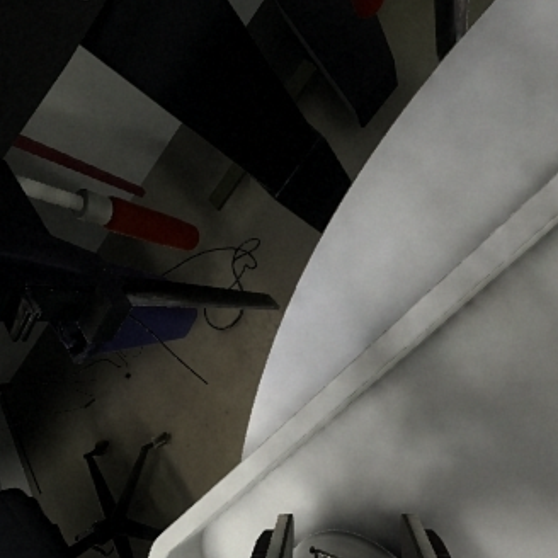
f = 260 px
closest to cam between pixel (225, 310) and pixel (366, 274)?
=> pixel (366, 274)
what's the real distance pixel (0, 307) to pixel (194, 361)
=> 1.22m
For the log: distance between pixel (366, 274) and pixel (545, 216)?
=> 0.08m
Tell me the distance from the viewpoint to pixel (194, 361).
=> 1.24m
